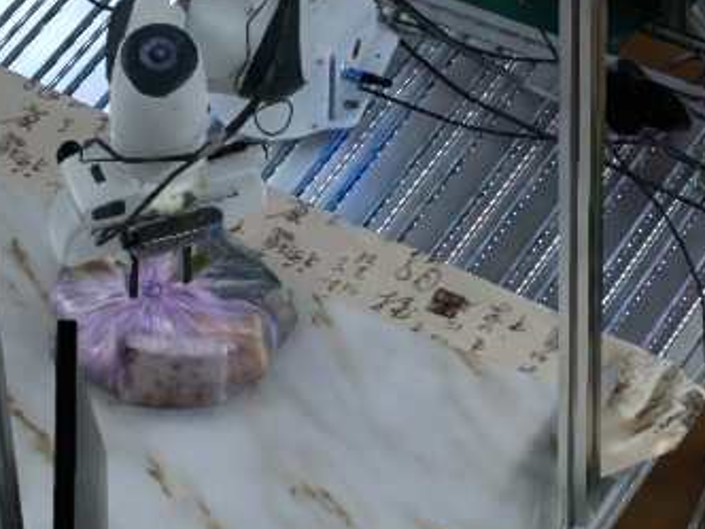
1. Looking at this photo, is point (77,166) farther from the camera than the computer monitor seen at (75,483)? Answer yes or no.
Yes.
2. If you measured from the camera, would point (480,30) or point (580,383) be closer?
point (580,383)
3. How far from the camera would you say point (49,92) is, in meters? Digits only.
4.3
4. What depth would a depth sensor at the camera report for point (340,292), in meters? Digits only.
4.1
5. Point (633,62) closer than 10 meters to the lens? Answer yes or no.
Yes.
